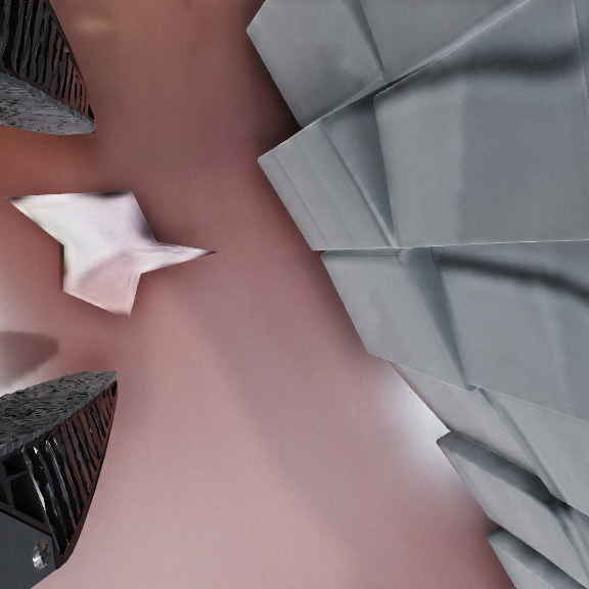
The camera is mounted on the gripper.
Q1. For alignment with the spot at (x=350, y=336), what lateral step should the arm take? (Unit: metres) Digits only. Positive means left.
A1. -0.054

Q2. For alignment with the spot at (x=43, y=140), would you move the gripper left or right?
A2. left

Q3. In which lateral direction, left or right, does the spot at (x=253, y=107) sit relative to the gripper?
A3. right

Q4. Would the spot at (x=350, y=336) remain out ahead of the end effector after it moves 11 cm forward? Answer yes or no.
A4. No.

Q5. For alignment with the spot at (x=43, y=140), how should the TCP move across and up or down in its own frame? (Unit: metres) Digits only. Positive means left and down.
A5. 0.021, -0.029

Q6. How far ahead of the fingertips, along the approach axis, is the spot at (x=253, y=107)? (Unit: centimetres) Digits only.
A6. 3.7

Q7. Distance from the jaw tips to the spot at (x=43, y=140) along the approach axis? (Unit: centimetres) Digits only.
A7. 1.4

